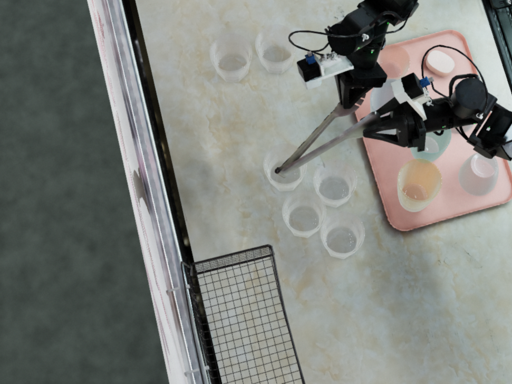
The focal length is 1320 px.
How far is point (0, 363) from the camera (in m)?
3.206
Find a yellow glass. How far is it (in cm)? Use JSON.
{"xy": [427, 183], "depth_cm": 256.7}
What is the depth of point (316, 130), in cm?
237.6
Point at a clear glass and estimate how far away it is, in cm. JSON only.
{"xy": [344, 228], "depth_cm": 256.6}
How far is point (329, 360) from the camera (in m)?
2.488
